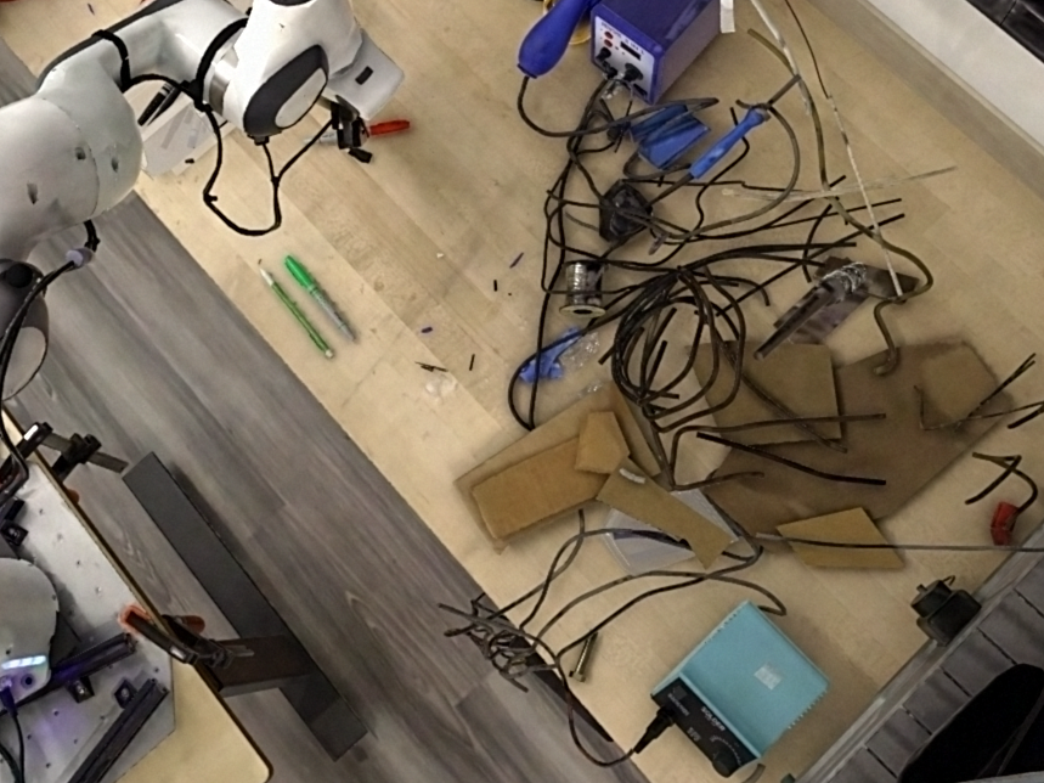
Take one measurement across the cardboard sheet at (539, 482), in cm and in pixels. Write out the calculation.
Actual size ≈ 6.9 cm
Opposite edges: (528, 457), (554, 513)
Apparent size = √((554 - 528)² + (513 - 457)²) = 62 px
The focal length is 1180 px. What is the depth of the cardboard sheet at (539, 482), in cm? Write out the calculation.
Depth = focal length · actual size / apparent size = 1180 · 6.9 / 62 = 131.3 cm
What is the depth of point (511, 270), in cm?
140.5
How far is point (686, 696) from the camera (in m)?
1.19
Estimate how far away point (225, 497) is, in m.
2.34
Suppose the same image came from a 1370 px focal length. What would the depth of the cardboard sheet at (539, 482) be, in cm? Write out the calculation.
Depth = focal length · actual size / apparent size = 1370 · 6.9 / 62 = 152.5 cm
